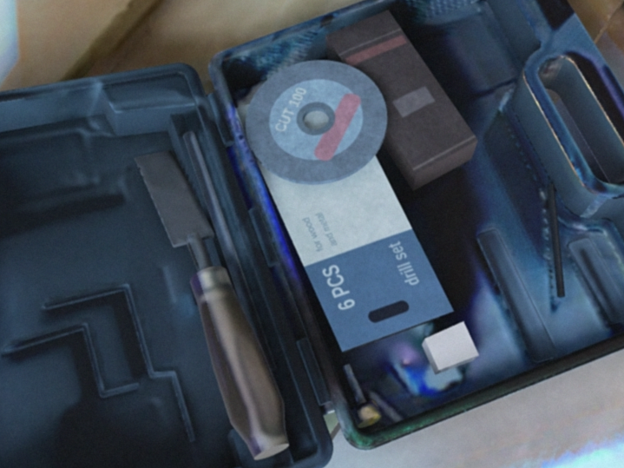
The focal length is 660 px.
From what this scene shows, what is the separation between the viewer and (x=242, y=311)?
1.152ft

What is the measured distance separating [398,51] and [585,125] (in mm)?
128

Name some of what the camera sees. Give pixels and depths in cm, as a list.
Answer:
- grey cutting disc [278, 144]: 40.4 cm
- flat rectangular box [357, 272]: 37.1 cm
- small brown box [422, 103]: 41.2 cm
- brown handled chisel [167, 187]: 40.2 cm
- small white block [442, 352]: 36.8 cm

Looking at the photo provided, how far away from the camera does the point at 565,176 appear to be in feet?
1.300

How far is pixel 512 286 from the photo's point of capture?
0.393 m

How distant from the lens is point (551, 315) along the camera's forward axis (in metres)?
0.390

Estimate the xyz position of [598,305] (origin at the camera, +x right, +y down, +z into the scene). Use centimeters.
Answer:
(16.9, 4.2, 38.9)

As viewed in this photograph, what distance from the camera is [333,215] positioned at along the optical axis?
0.386 meters

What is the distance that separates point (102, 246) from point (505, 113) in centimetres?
26.9

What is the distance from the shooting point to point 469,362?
0.385m

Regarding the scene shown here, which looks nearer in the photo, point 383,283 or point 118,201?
point 383,283

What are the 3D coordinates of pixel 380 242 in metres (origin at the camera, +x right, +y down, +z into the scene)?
(0.039, 0.005, 0.376)

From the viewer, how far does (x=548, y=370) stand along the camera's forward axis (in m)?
0.346

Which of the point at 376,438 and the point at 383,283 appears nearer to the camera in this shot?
the point at 376,438

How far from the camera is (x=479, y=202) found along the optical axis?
417 mm

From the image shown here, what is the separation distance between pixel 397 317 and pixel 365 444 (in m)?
0.068

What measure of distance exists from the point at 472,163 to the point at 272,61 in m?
0.149
